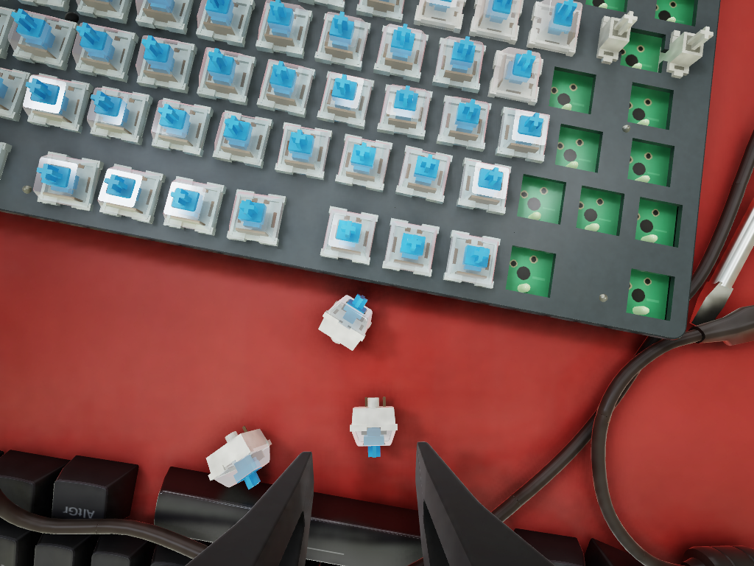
Q1. Which way should the end effector shift to line up with the long screwdriver located at (738, 250), left or right? Tell me briefly.
A1. Easy: right.

Q2. Before grasping the usb cable located at (736, 325), should you move the gripper right?
A2. yes

Q3. Camera distance of the usb cable located at (736, 325), in centimetres? Tell me briefly.
A3. Looks like 11.6 cm.

Q4. What's the offset between my fingertips and the altgr keycap located at (101, 494), per axis of my own frame, in centimetres? Tell me briefly.
A4. Move the gripper 8.5 cm to the left, 1.6 cm down and 0.5 cm forward.

Q5. Determine if the end effector, advanced 6.7 cm along its pointing direction, would still be short of the long screwdriver located at (738, 250).
A5. no

Q6. The long screwdriver located at (738, 250): how far above or below the gripper axis, as the wrist camera sees it, in centimetres? Tell me briefly.
A6. 5.7 cm up in the wrist view.

Q7. How far away along the pointing direction is pixel (132, 392) from the gripper fingertips, in centimetres? Tell me briefly.
A7. Approximately 2.6 cm.

Q8. What is the remaining forward travel for the fingers to reach pixel (264, 152), in centimetres? Tell me briefly.
A8. I'd say 3.3 cm.

